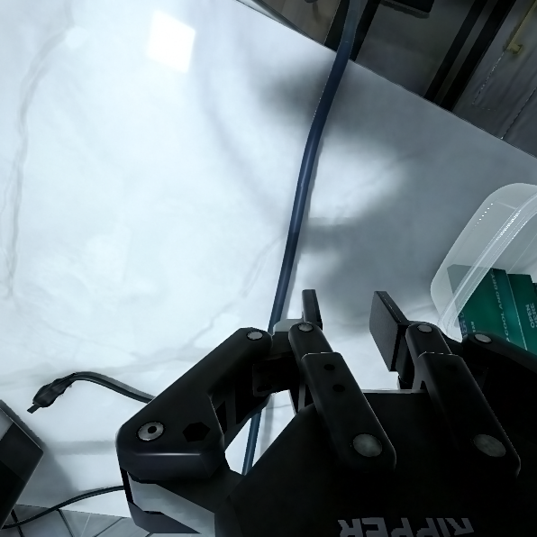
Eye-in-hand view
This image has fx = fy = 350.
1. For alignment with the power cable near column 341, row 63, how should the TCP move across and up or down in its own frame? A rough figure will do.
0.01 m right, then 0.12 m up
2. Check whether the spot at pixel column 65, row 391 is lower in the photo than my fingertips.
yes
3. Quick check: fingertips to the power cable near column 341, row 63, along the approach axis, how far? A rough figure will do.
0.11 m
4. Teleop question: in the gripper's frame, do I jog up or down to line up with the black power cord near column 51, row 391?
down
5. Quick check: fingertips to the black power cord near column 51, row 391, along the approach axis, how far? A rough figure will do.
0.14 m
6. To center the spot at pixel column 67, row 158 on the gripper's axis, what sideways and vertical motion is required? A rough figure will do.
0.19 m left, then 0.06 m up
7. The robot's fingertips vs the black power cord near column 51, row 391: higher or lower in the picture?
higher
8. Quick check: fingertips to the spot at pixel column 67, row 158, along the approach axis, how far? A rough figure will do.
0.12 m
